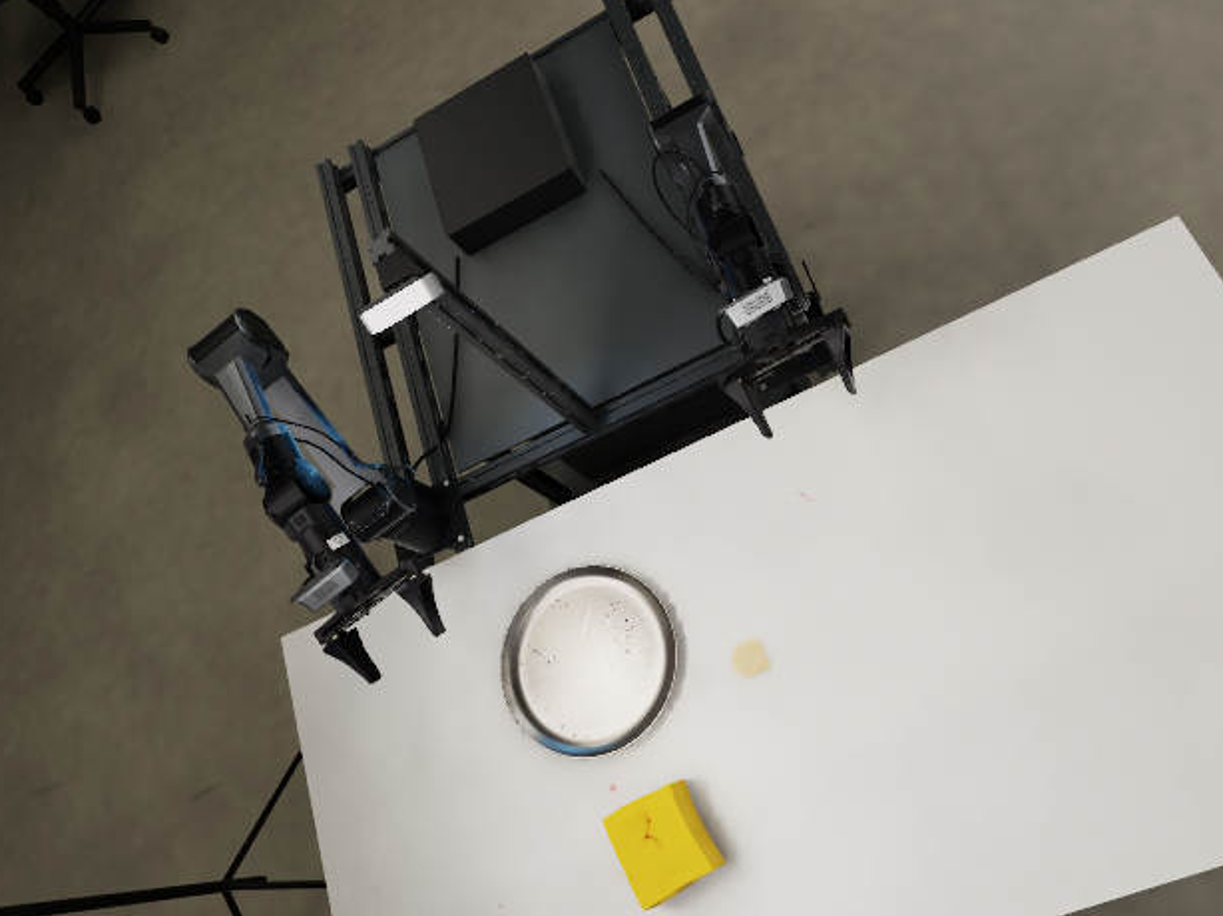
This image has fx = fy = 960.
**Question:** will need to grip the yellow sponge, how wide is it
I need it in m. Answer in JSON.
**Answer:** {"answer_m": 0.1}

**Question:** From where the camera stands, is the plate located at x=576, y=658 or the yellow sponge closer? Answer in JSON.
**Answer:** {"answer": "yellow sponge"}

